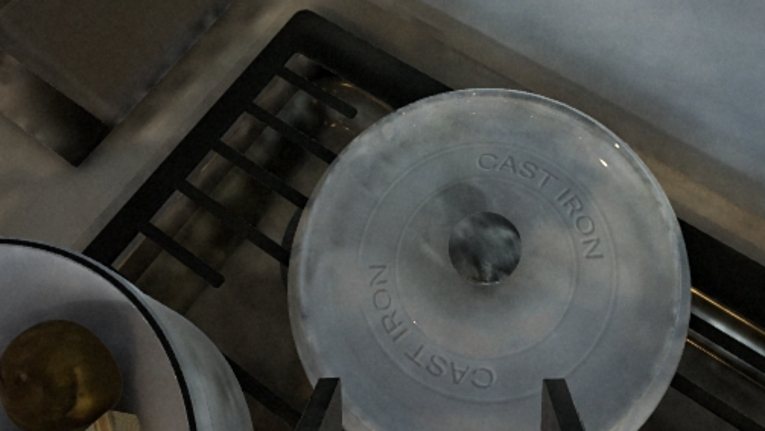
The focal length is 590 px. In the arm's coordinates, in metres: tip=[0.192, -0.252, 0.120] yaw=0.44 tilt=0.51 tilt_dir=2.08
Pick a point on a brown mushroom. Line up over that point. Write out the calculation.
Brown mushroom: pixel (43, 361)
Spot straight below the gripper: (455, 396)
Offset right in the image ~ -0.212 m
Offset up in the image ~ 0.017 m
Image right, in the arm's axes = (cos(yaw), sin(yaw)) = (cos(0.44), sin(0.44)) = (0.905, 0.426)
Image up, in the arm's axes = (-sin(yaw), cos(yaw)) = (-0.426, 0.905)
Move = offset right * image right + offset up * image up = -0.212 * (0.905, 0.426) + 0.017 * (-0.426, 0.905) = (-0.199, -0.075) m
Goal = tip + move = (0.192, -0.252) + (-0.199, -0.075) = (-0.007, -0.327) m
Length of the move = sqrt((-0.199)**2 + (-0.075)**2) = 0.213 m
Lined up to begin with (within 0.02 m)? 0.213 >= 0.02, so no
